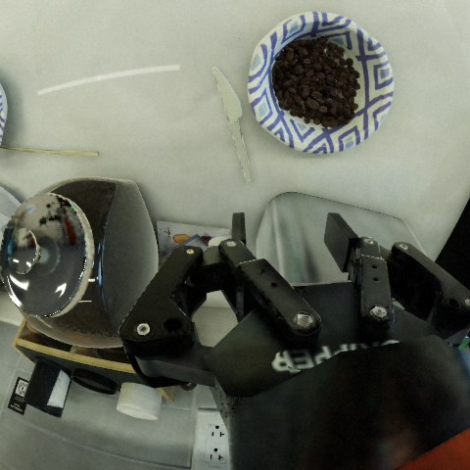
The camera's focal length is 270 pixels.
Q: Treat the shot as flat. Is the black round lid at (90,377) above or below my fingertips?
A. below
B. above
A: A.
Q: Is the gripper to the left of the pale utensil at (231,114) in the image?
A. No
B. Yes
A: A.
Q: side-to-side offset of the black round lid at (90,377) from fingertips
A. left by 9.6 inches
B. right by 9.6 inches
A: A.
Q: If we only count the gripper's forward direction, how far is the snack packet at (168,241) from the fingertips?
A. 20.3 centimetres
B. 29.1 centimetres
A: A.
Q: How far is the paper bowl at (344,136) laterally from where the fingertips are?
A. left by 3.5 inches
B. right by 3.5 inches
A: B.
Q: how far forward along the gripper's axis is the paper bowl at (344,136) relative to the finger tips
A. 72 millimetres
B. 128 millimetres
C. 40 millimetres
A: B.
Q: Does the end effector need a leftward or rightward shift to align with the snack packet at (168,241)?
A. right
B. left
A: B.
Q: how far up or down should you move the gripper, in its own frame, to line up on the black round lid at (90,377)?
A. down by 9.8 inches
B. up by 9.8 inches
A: A.
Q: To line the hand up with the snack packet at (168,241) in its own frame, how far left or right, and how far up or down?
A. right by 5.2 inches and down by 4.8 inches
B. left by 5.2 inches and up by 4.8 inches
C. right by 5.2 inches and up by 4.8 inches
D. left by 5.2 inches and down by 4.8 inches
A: D.
